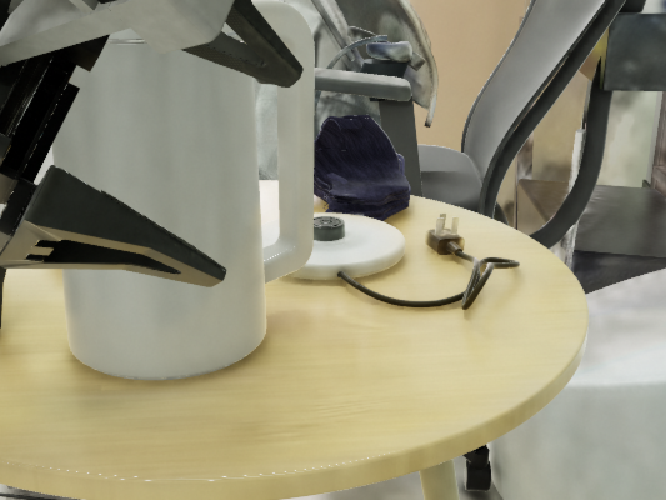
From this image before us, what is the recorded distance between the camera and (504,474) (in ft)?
5.207

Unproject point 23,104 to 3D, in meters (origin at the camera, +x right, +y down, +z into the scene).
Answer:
(-0.100, -0.047, 0.289)

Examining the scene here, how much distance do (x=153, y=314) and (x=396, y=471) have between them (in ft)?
0.611

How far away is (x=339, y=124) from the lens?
95.5cm

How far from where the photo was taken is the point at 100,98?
0.542 meters

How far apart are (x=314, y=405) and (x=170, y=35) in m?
0.365

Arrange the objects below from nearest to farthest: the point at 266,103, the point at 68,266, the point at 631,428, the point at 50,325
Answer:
the point at 68,266 → the point at 50,325 → the point at 631,428 → the point at 266,103

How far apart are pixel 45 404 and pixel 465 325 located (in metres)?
0.311

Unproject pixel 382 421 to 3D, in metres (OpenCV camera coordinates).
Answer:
(0.031, 0.107, 0.560)

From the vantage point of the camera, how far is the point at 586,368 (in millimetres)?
1424

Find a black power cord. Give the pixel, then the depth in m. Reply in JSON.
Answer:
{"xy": [447, 246], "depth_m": 0.825}

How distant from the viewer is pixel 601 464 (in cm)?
138.0

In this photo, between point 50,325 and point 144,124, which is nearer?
point 144,124

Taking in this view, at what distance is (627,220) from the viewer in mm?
2022

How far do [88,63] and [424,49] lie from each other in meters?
1.355

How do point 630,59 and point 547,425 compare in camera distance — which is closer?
point 547,425

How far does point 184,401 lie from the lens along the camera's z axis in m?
0.581

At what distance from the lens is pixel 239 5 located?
13.44 inches
